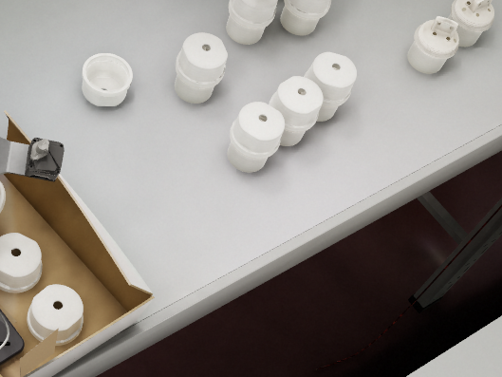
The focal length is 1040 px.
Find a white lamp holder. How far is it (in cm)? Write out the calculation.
Pixel: (263, 141)
Edges: (243, 154), (272, 107)
Size in the image = √((272 - 243)² + (154 - 107)²) = 55 px
True size ≈ 5.3 cm
Distance from the camera = focal length × true size / size in the image = 1040 × 5.3 / 55 = 100.2 cm
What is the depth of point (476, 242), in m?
1.659
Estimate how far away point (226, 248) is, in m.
1.003
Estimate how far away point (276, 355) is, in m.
1.793
